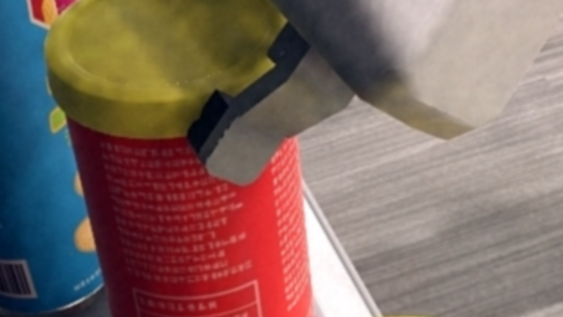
| larger camera distance pixel (425, 137) or pixel (61, 87) | pixel (425, 137) |
| depth offset pixel (268, 34) relative to pixel (485, 87) (millimeters) | 68 |
| depth reading for pixel (273, 310) (millimeters) | 393 |
| pixel (124, 67) range from camera (millimeters) | 345 |
